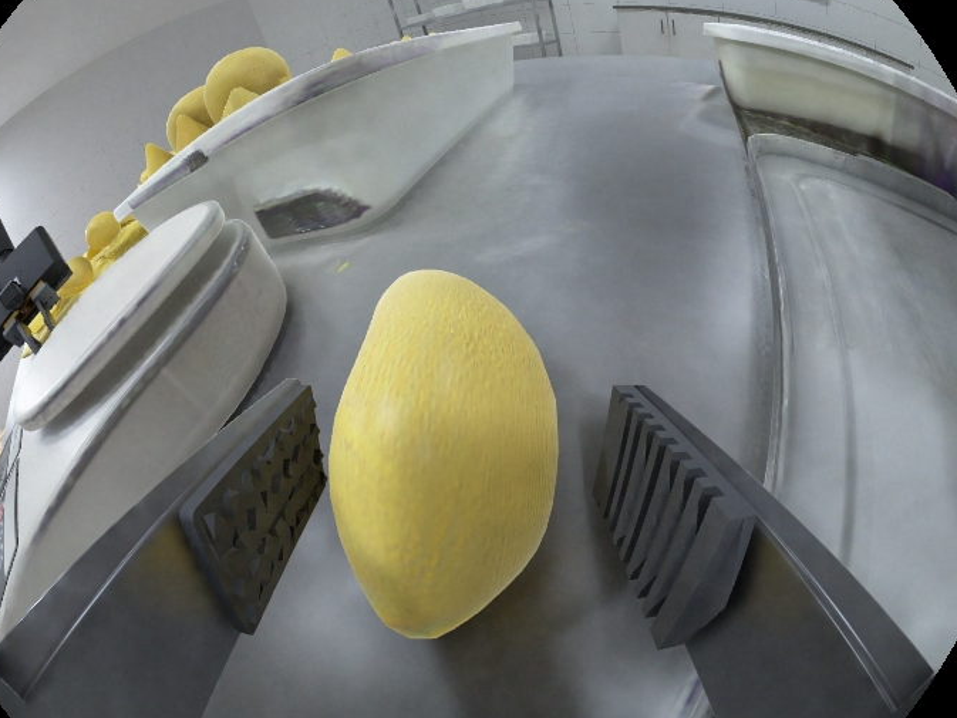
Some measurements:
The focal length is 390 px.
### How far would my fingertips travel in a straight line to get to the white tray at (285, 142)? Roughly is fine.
about 16 centimeters

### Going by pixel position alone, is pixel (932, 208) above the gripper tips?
yes

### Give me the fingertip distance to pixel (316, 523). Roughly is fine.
about 5 centimeters

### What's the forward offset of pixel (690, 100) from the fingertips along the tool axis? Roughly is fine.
about 27 centimeters

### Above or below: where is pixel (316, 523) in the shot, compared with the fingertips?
below

